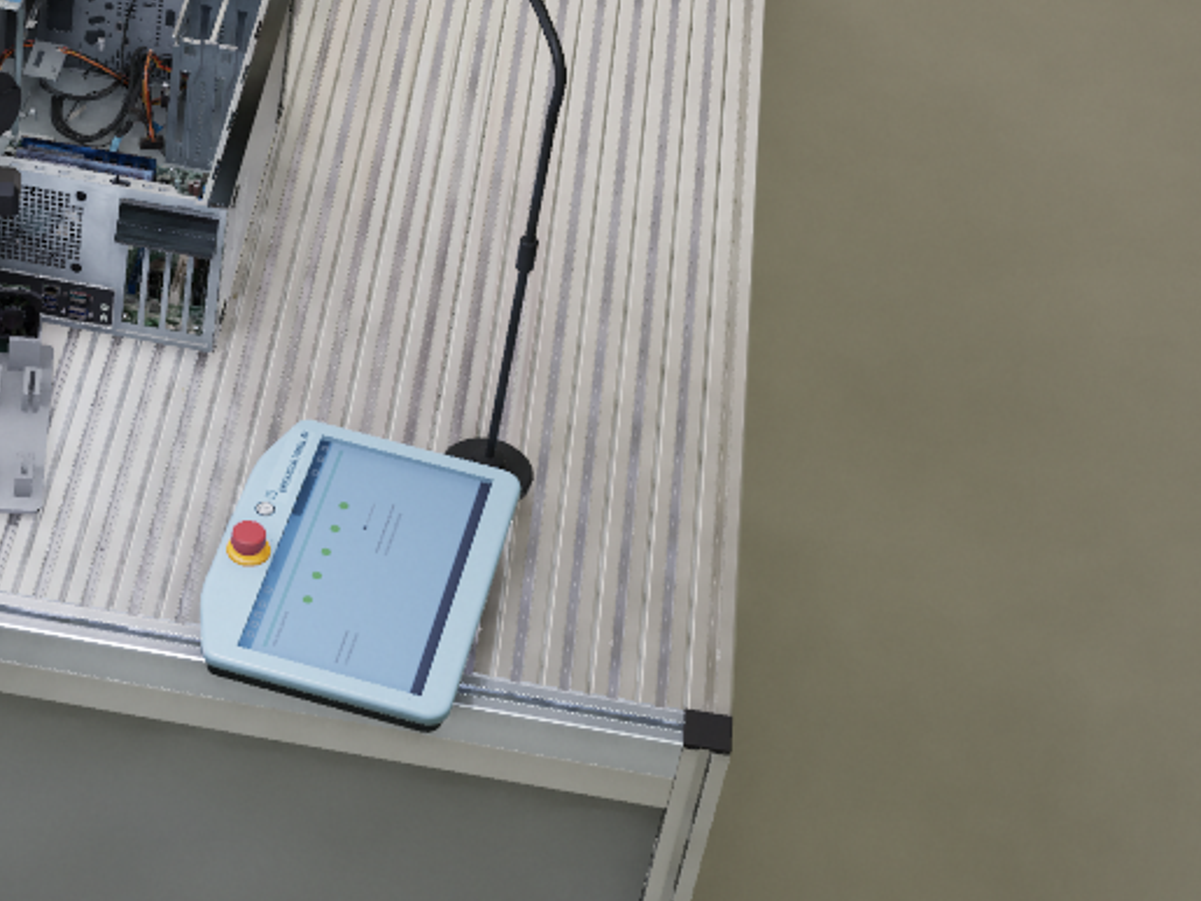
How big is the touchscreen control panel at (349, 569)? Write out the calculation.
Real size: about 22.6 cm
Edge pixels: (224, 535), (485, 607)
Apparent size = sqrt((485 - 224)^2 + (607 - 535)^2) = 271 px
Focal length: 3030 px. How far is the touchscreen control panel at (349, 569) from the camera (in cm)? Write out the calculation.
Distance = focal length * real size / apparent size = 3030 * 22.6 / 271 = 252.7 cm
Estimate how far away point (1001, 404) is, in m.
4.102
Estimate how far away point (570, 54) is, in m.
3.233
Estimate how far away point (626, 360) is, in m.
2.846
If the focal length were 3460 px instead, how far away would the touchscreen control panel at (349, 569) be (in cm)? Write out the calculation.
Distance = focal length * real size / apparent size = 3460 * 22.6 / 271 = 288.5 cm
